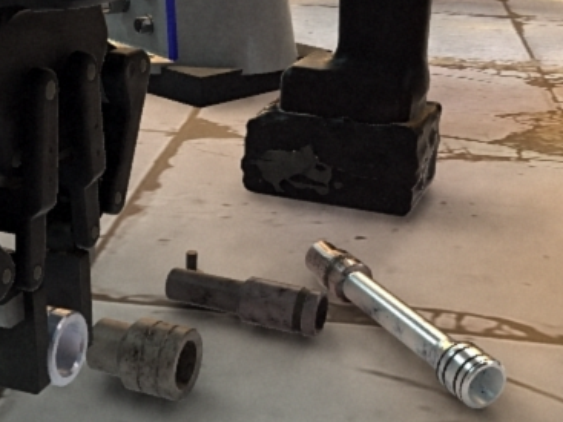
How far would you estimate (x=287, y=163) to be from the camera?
26.71 inches

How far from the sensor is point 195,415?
1.438 ft

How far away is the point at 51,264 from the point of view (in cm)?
36.8

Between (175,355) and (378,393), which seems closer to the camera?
(175,355)

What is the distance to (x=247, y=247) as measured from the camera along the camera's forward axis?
613 mm

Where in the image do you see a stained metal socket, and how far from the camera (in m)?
(141, 367), 0.435 m

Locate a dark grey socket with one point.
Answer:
(263, 303)

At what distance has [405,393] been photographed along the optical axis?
465 millimetres

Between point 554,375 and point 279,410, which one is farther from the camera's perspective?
point 554,375

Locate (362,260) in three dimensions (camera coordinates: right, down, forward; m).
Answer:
(0.045, 0.028, 0.604)

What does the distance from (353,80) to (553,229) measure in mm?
151

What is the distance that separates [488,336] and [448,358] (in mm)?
70

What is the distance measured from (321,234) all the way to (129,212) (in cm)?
11.8

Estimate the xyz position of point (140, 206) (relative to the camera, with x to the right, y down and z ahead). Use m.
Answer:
(-0.087, -0.003, 0.667)

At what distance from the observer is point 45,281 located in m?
0.371

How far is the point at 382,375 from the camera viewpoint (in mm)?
480

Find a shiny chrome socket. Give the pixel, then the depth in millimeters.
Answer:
(62, 350), 373 millimeters

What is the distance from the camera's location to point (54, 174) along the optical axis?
1.073 feet

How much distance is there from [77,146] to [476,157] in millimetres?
499
